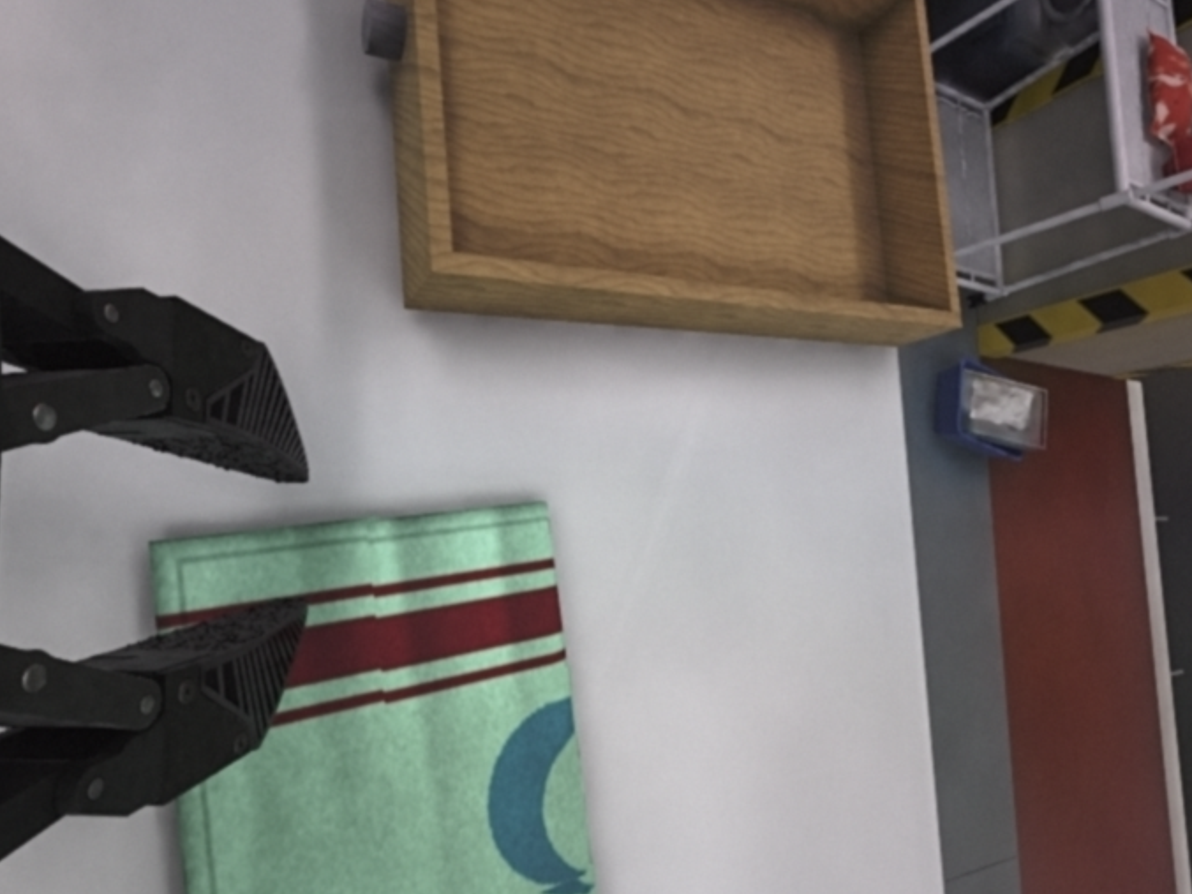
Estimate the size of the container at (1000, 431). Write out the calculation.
Actual size ≈ 30.5 cm
Edges: (936, 389), (1045, 435)
Size in pixels = sqrt((1045 - 936)^2 + (435 - 389)^2) = 118 px
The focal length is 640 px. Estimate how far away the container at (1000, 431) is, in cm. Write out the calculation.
Distance = focal length * actual size / size in pixels = 640 * 30.5 / 118 = 165.4 cm
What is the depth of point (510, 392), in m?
0.272
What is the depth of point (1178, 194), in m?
1.338
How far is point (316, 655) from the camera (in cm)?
22.1
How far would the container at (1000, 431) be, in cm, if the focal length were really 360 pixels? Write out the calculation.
Distance = focal length * actual size / size in pixels = 360 * 30.5 / 118 = 93.1 cm
